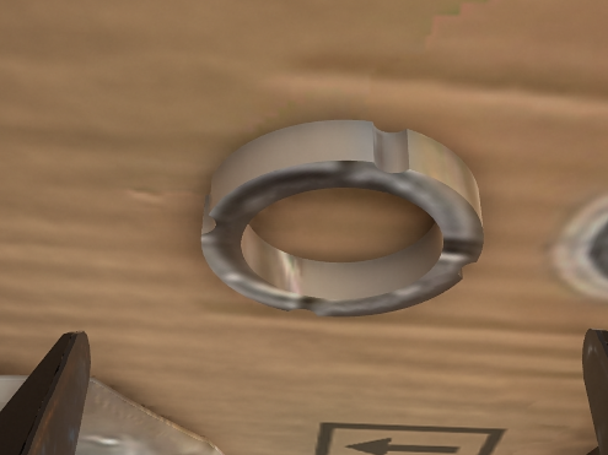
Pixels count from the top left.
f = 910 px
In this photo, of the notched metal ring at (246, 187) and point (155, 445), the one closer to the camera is the notched metal ring at (246, 187).
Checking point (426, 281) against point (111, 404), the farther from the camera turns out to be point (111, 404).
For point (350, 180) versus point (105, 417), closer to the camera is point (350, 180).
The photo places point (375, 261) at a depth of 14 cm.
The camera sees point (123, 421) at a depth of 18 cm.
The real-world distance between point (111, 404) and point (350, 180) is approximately 9 cm.
